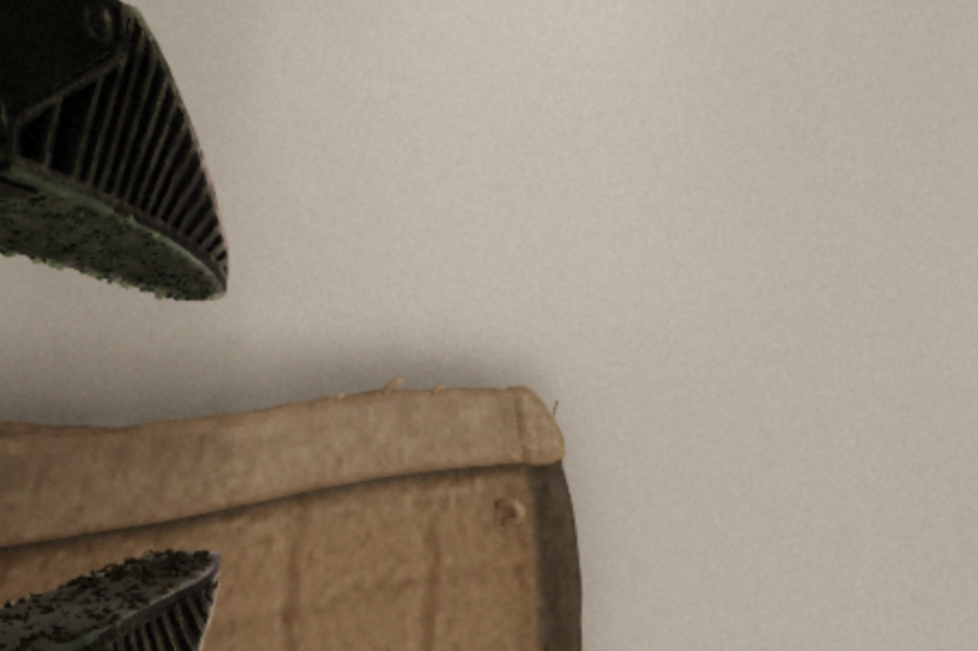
Which direction along the image's vertical axis must the gripper shift to point at the spot at 591,643?
down
I need to line up with the spot at 364,430. How far sideways? Measure in centimeters.
right by 0.7
Please report the left/right offset of the spot at 634,430 from the gripper. Measure in centimeters.
right by 5.0
how far sideways is the spot at 591,643 from the tool tip
Measure in centimeters.
right by 4.2
How much approach distance remains between the fingertips and the spot at 591,643? Measure in centimeters. Leave out the unit.
12.0
